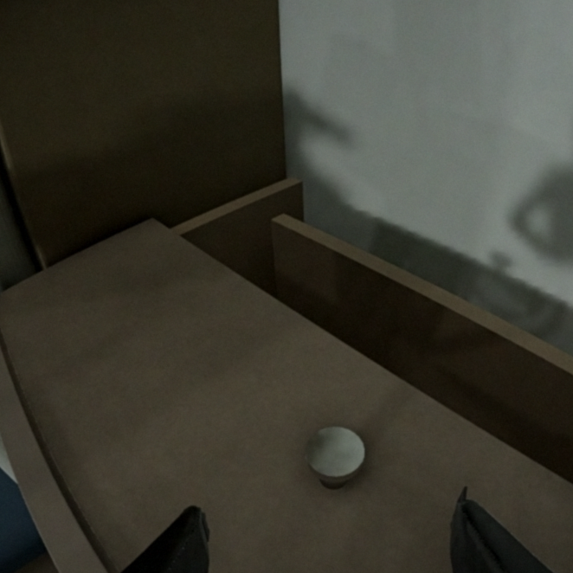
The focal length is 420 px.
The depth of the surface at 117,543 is 14 cm.
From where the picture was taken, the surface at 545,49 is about 21 cm away.
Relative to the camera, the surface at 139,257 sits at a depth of 31 cm.
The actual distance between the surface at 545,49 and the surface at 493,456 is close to 24 cm.
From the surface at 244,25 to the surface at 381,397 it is 33 cm.
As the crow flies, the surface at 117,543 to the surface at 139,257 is 21 cm.
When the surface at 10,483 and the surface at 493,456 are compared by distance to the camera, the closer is the surface at 493,456.
